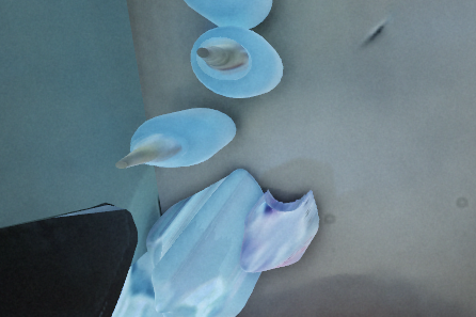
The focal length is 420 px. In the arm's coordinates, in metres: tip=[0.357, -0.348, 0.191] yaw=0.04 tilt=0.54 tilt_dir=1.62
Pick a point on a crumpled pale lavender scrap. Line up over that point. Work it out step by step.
Crumpled pale lavender scrap: pixel (264, 231)
Where the gripper would land: (308, 127)
Error right in the image ≈ -0.025 m
Error up in the image ≈ -0.056 m
Image right, in the arm's axes = (cos(yaw), sin(yaw)) = (cos(0.04), sin(0.04)) = (0.999, 0.040)
Image up, in the arm's axes = (-sin(yaw), cos(yaw)) = (-0.040, 0.999)
Move = error right · image right + error up · image up = -0.025 · (0.999, 0.040) + (-0.056) · (-0.040, 0.999) = (-0.023, -0.057) m
New position = tip + move = (0.357, -0.348) + (-0.023, -0.057) = (0.334, -0.405) m
Distance to move = √((-0.023)² + (-0.057)²) = 0.061 m
Lined up already (within 0.02 m)? 0.061 ≥ 0.02, so no
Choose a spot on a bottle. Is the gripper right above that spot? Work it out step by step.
Bottle: pixel (217, 62)
Where the gripper would land: (308, 127)
Error right in the image ≈ -0.033 m
Error up in the image ≈ 0.033 m
Image right, in the arm's axes = (cos(yaw), sin(yaw)) = (cos(0.04), sin(0.04)) = (0.999, 0.040)
Image up, in the arm's axes = (-sin(yaw), cos(yaw)) = (-0.040, 0.999)
Move = error right · image right + error up · image up = -0.033 · (0.999, 0.040) + 0.033 · (-0.040, 0.999) = (-0.034, 0.032) m
New position = tip + move = (0.357, -0.348) + (-0.034, 0.032) = (0.323, -0.316) m
Distance to move = √((-0.034)² + 0.032²) = 0.047 m
Lined up (within 0.02 m)? 0.047 ≥ 0.02, so no
